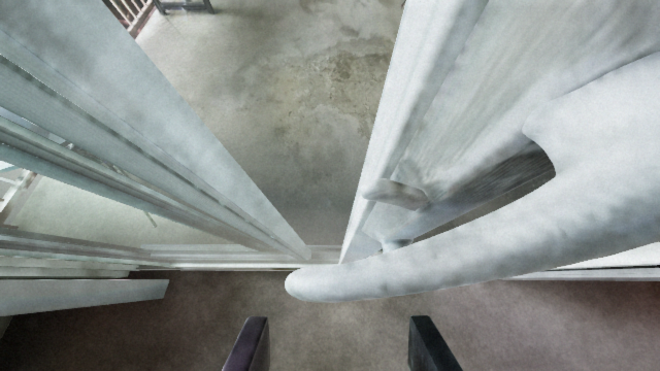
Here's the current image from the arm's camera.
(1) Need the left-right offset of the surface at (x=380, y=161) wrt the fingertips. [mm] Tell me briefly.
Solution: Just about 18 millimeters right.
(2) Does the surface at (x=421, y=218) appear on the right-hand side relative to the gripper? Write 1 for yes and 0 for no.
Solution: 1
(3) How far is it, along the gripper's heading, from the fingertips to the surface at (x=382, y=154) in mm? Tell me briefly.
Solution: 13 millimeters in the pointing direction.
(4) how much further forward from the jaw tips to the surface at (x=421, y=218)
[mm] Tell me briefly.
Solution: That'd be 28 millimeters.
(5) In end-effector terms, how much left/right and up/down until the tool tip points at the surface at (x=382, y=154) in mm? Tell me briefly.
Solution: That's 18 millimeters right and 71 millimeters up.
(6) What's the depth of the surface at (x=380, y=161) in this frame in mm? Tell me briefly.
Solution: Roughly 90 millimeters.
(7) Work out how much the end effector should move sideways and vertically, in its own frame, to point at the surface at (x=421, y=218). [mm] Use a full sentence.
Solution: It's 43 millimeters right and 39 millimeters up in the gripper's frame.
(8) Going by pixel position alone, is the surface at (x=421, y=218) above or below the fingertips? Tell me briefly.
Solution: In the image, the surface at (x=421, y=218) is above the fingertips.
